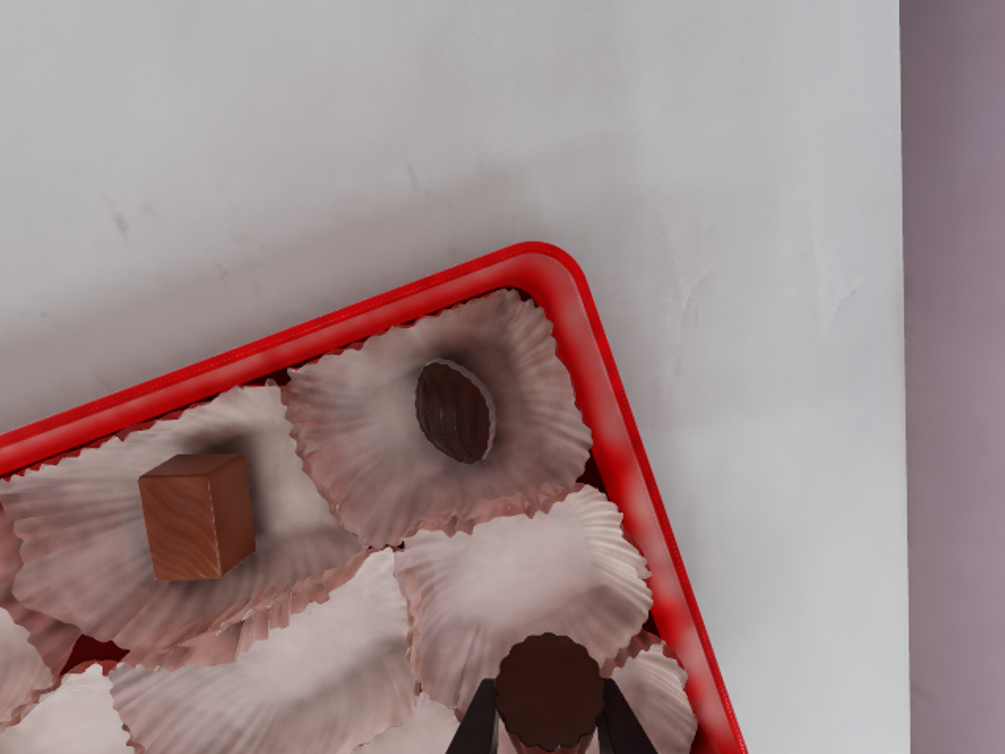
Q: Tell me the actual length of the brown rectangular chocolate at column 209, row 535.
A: 0.037 metres.
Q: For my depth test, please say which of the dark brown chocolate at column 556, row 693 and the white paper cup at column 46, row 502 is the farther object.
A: The white paper cup.
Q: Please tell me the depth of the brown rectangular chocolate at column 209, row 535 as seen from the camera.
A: 0.109 metres.
